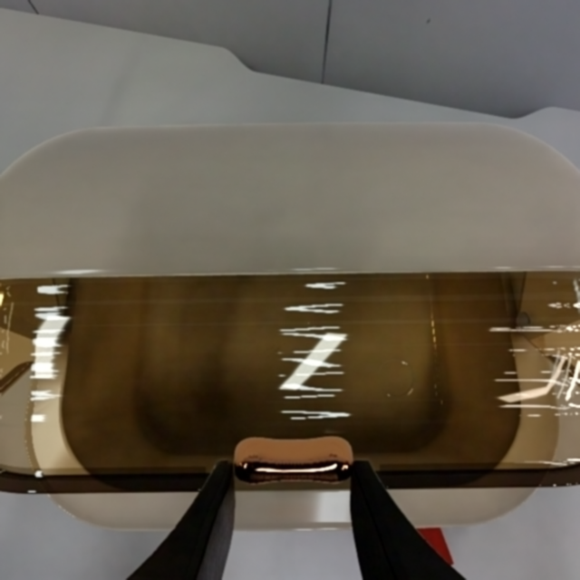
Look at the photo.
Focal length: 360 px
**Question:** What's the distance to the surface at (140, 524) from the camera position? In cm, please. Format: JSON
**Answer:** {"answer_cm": 21.9}

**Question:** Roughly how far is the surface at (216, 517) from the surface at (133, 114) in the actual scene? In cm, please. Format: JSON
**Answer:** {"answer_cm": 48.5}

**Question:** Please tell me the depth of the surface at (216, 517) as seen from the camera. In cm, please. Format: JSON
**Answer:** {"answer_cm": 10.5}

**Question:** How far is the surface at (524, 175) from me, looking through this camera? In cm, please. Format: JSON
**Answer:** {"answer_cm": 14.5}

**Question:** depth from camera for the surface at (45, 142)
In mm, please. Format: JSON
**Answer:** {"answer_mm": 170}

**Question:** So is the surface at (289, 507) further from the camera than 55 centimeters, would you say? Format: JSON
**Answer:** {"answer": false}

